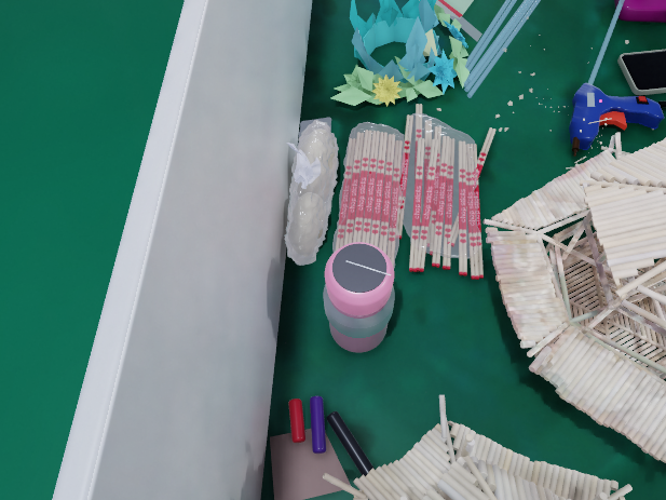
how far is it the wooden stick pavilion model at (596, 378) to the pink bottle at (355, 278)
around 22.3 centimeters

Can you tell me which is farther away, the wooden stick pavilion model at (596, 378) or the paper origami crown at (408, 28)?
the paper origami crown

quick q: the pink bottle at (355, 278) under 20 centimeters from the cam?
nope

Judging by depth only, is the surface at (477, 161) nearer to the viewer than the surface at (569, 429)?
nope

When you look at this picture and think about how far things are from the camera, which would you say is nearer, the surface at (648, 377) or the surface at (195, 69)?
the surface at (195, 69)

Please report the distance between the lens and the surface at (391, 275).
around 50.4 centimeters

